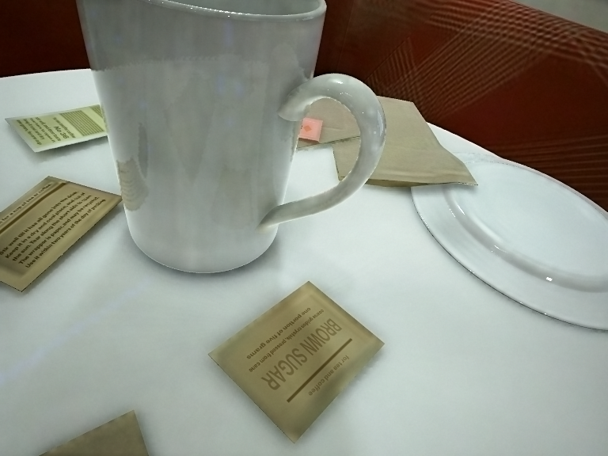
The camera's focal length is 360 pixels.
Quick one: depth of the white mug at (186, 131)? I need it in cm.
12.5
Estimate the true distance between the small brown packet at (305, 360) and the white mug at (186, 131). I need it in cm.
10.7
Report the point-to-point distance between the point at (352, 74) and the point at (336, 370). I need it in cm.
109.3
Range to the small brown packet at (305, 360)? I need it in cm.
15.9
